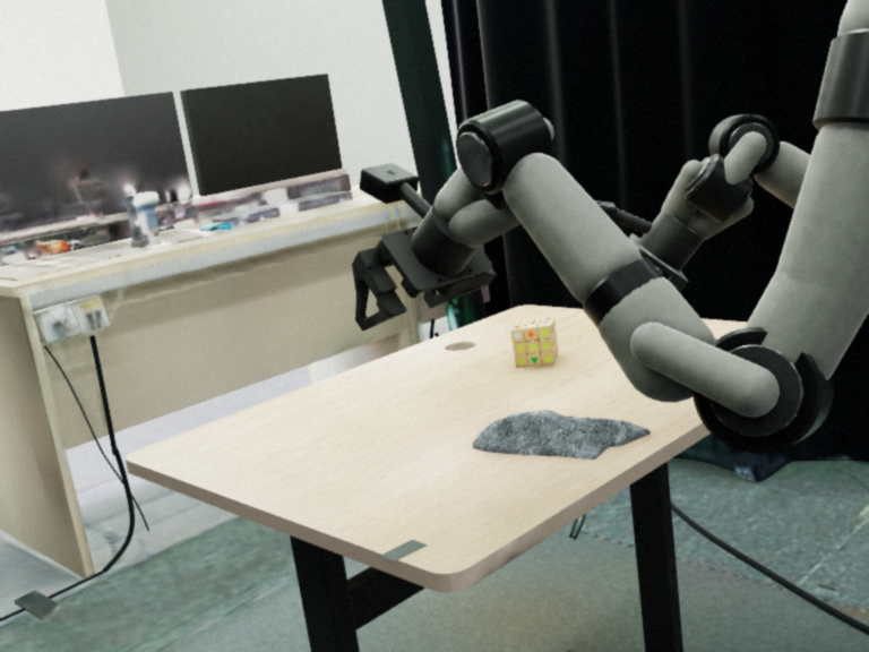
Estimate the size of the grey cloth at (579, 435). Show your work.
True span ≈ 17.3 cm
Opposite edges: (483, 429), (636, 439)
Apparent span = √((636 - 483)² + (439 - 429)²) = 153 px
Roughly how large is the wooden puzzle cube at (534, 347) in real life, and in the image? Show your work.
True span ≈ 6.9 cm
Opposite edges: (532, 319), (536, 365)
Apparent span = √((536 - 532)² + (365 - 319)²) = 46 px
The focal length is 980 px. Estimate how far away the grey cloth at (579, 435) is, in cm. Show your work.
Depth = focal length · true span / apparent span = 980 · 17.3 / 153 = 110.8 cm
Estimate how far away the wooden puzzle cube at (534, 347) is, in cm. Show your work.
Depth = focal length · true span / apparent span = 980 · 6.9 / 46 = 147.0 cm
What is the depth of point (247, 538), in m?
2.60
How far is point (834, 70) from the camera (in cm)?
66.2
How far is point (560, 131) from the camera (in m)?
2.74
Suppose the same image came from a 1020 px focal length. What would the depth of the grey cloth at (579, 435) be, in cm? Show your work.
Depth = focal length · true span / apparent span = 1020 · 17.3 / 153 = 115.3 cm
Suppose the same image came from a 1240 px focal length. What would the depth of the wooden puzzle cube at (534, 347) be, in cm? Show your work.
Depth = focal length · true span / apparent span = 1240 · 6.9 / 46 = 186.0 cm
